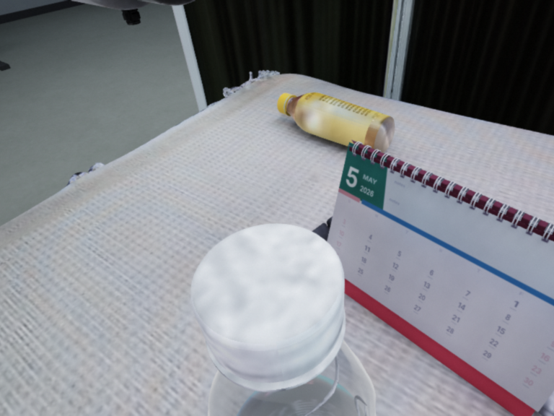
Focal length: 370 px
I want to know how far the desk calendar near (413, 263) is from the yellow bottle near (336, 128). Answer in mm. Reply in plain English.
I'd say 282 mm.
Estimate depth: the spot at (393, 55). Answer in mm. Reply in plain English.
Estimated at 969 mm.
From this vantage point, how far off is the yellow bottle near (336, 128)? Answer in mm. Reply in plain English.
Looks like 516 mm.
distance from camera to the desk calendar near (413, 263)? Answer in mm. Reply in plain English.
The camera is 281 mm from the desk calendar near (413, 263).
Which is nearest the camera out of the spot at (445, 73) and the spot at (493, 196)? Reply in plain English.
Should be the spot at (493, 196).
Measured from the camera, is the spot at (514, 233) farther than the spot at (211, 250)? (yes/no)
yes
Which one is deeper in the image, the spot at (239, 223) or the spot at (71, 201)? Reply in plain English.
My answer is the spot at (71, 201).
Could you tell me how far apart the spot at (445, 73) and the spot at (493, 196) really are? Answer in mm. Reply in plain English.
About 637 mm, straight-line.
